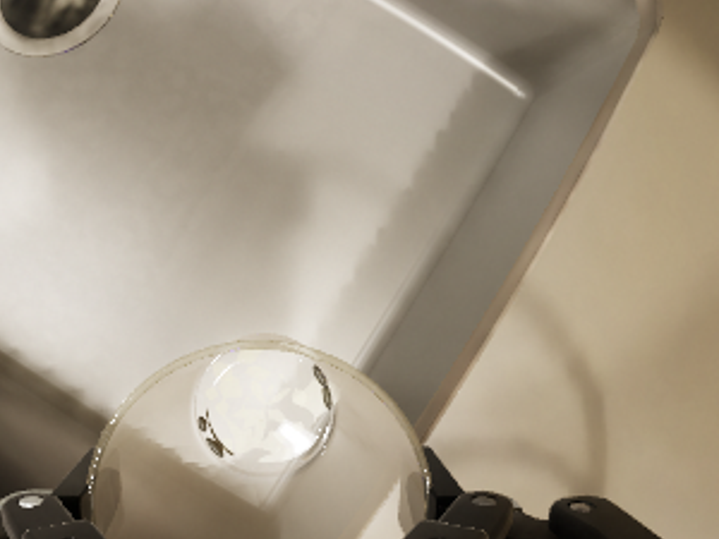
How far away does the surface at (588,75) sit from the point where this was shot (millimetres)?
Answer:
370 mm.
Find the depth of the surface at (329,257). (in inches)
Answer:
17.9 in.
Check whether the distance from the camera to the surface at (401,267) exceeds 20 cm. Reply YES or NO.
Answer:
YES.
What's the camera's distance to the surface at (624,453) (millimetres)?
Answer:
281 mm.
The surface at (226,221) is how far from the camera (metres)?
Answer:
0.444 m.
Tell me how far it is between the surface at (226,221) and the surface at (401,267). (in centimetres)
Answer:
12.5 cm.
